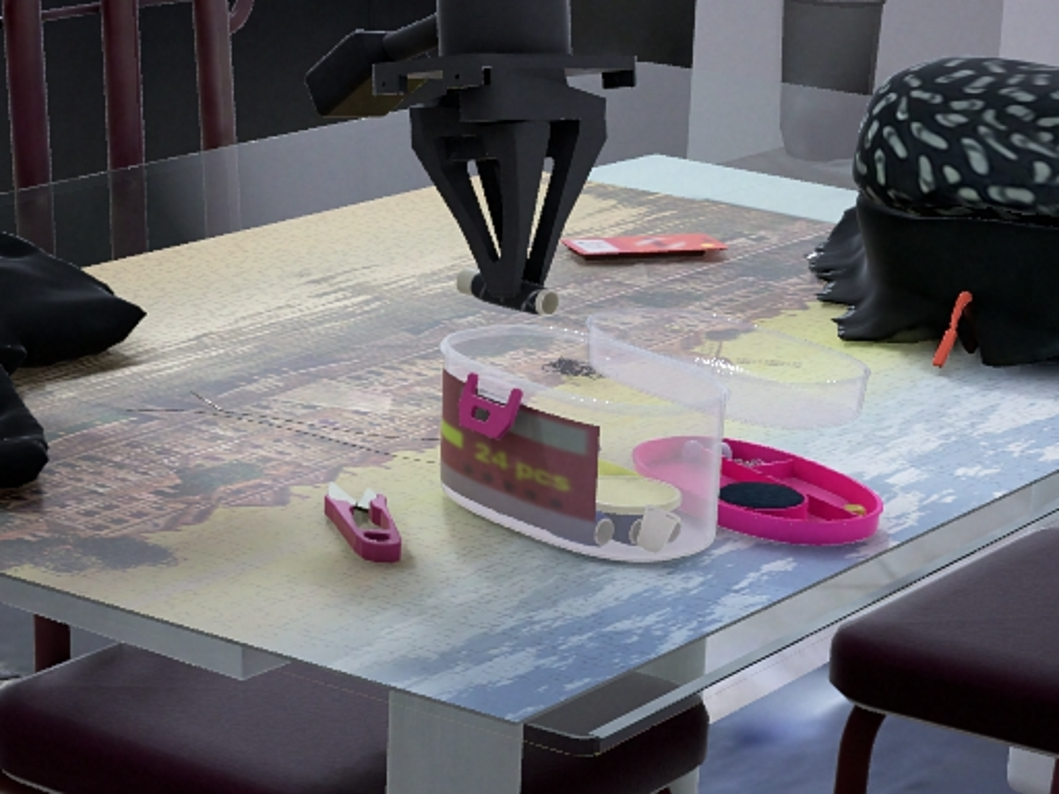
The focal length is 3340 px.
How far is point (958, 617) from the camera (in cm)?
231.5
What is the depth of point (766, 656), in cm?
129.1
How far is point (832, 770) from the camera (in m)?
3.263
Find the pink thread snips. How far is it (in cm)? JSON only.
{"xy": [371, 546], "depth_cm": 137.0}
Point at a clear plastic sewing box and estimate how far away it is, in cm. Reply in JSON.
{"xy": [623, 389], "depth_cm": 146.7}
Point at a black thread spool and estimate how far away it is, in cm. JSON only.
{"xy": [538, 298], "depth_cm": 142.2}
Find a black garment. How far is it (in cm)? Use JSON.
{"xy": [913, 290], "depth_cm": 177.3}
